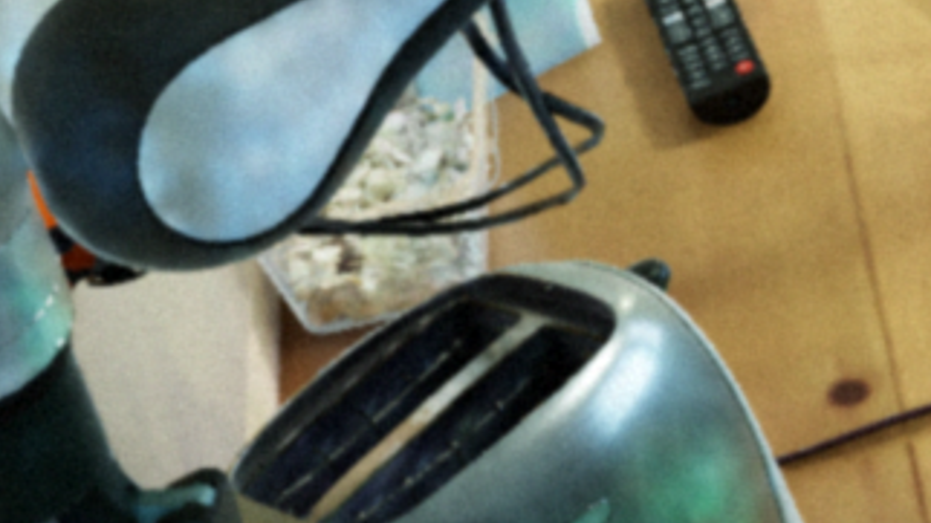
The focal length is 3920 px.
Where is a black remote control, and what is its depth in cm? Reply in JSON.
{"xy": [701, 67], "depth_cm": 204.1}
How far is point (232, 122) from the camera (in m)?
1.117
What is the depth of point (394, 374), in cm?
165.3
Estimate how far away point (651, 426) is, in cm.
158.9
